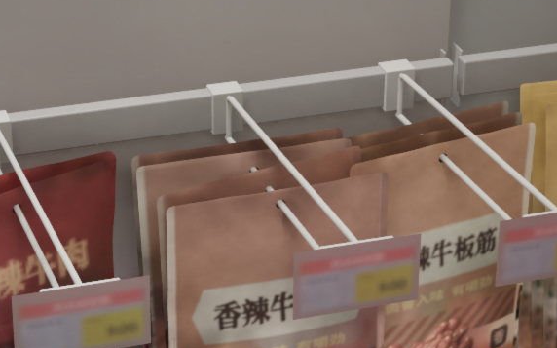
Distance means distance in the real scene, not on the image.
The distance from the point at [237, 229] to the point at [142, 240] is 0.1 metres.
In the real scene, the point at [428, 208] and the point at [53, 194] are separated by 0.3 metres, point to point.
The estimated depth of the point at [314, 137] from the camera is 1.4 metres.
